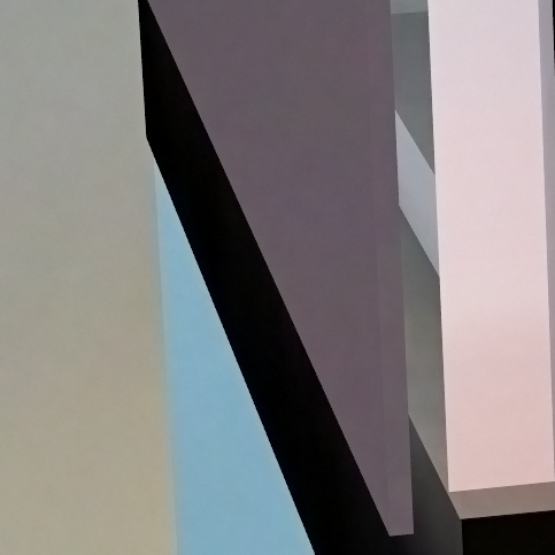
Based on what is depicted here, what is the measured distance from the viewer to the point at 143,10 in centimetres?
316.2

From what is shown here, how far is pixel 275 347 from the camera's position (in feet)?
8.383

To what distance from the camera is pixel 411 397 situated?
81.83 inches

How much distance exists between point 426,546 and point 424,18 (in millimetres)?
528

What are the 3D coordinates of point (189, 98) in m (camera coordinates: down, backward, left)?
(-0.110, -2.904, 0.054)

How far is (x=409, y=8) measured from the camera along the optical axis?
2.517 meters

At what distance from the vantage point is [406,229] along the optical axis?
2316mm

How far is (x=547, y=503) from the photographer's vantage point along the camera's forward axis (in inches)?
76.50

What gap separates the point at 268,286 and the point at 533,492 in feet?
2.038

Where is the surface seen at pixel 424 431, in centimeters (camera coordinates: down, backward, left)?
(6.6, -203.5, -6.3)

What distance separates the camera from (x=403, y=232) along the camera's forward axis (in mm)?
2311

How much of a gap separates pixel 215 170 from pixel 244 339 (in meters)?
0.125

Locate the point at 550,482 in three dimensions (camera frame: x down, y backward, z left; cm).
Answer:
(8.5, -196.7, -11.4)

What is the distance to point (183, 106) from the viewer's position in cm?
294.5

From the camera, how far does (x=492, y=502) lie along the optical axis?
194.8 centimetres
